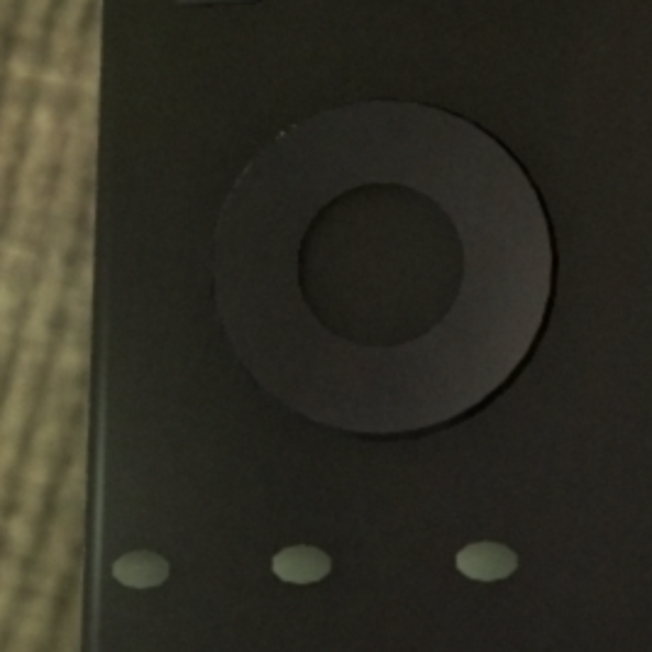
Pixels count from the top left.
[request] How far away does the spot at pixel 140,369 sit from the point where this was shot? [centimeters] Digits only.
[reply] 8.1
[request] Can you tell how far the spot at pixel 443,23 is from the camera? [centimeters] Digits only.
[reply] 8.1
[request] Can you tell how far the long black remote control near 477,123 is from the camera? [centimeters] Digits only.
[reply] 7.9
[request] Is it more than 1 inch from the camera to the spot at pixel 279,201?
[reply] yes
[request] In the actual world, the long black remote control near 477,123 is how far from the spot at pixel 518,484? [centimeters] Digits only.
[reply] 3.0
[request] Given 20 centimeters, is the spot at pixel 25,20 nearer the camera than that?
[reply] yes
